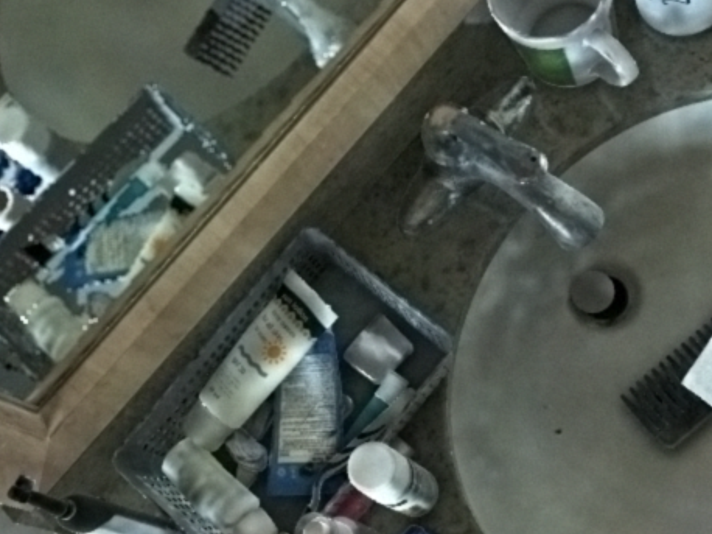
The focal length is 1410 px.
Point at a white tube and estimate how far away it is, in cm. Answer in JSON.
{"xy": [272, 351], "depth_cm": 104.6}
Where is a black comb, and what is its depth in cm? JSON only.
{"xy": [677, 425], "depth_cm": 113.0}
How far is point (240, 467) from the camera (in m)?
1.058
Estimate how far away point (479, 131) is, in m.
0.999
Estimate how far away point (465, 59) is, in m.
1.125
